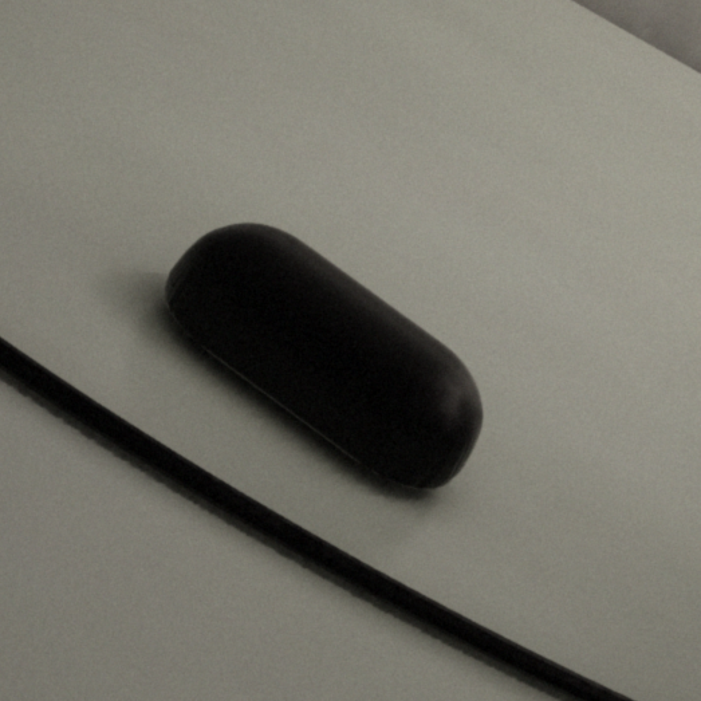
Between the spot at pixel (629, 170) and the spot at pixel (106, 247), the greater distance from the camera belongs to the spot at pixel (629, 170).
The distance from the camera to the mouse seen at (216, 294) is 59cm.
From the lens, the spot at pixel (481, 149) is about 100cm away.
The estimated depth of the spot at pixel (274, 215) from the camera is 74cm.
